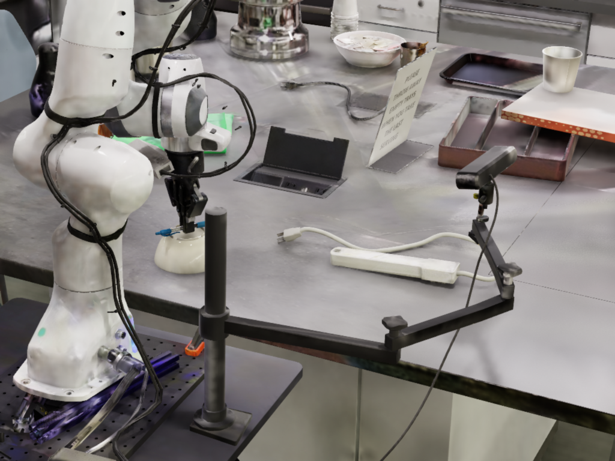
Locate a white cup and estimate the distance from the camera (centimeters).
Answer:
[567, 68], 328.9 centimeters

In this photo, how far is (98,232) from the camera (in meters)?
2.016

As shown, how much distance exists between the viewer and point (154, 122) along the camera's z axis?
2335 millimetres

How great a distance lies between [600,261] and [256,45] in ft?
4.860

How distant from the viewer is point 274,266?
2.587m

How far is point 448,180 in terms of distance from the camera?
2991 millimetres

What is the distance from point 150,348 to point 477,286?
654mm

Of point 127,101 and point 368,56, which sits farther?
point 368,56

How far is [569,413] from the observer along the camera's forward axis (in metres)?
2.159

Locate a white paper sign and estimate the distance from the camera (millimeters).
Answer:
(408,90), 3046 millimeters

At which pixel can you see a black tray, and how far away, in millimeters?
(521, 79), 3645 millimeters

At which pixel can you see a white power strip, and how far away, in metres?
(392, 265), 2.539 metres

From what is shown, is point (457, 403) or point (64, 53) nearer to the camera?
point (64, 53)

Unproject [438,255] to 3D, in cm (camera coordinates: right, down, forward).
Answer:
(26.3, 5.0, 264.2)

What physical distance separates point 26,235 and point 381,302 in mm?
765

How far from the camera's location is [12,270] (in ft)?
8.532

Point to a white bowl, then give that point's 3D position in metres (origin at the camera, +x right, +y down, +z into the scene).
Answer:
[354, 43], at (0.135, -0.536, 3.764)

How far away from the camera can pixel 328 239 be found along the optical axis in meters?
2.702

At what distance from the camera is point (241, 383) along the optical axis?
220.0 centimetres

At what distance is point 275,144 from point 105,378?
1091mm

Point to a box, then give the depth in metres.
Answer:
(586, 119), 3.156 metres

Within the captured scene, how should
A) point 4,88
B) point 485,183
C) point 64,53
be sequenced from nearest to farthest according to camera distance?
1. point 64,53
2. point 485,183
3. point 4,88

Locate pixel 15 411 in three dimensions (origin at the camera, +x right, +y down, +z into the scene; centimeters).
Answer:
(-46.6, 28.9, 209.2)
